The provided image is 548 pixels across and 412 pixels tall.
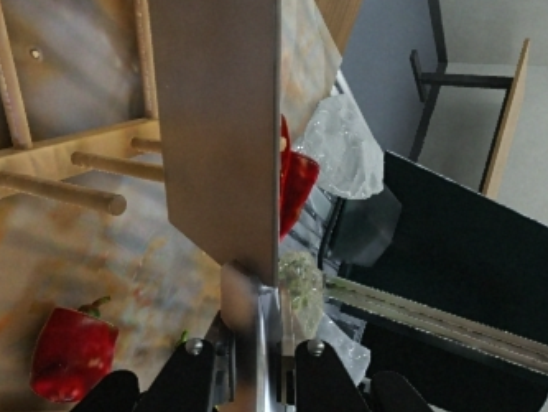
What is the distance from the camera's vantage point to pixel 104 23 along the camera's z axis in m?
0.29

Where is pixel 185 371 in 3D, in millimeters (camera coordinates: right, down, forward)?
(-24, 44, 119)

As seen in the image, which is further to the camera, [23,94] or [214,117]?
[23,94]

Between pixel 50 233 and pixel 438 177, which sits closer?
pixel 50 233

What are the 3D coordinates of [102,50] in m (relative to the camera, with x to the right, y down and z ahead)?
(-0.108, -0.097, 0.290)

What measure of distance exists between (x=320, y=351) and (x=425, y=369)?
110.2 centimetres

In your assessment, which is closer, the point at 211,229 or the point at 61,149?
the point at 211,229

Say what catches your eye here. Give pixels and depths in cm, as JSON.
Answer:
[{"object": "short red pepper", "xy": [63, 374], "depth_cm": 26.3}, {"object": "translucent plastic bag", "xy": [341, 126], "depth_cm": 53.9}]

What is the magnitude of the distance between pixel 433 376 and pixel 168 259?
3.042 ft

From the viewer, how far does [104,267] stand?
32.3 centimetres

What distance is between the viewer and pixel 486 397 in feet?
3.31

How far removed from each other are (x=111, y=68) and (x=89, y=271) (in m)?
0.14

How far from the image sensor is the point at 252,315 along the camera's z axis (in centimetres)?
13.6

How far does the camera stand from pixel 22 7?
24.4 centimetres

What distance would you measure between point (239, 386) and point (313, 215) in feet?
1.64

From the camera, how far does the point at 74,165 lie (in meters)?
0.27

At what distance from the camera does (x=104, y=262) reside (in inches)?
12.67

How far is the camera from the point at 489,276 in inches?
26.37
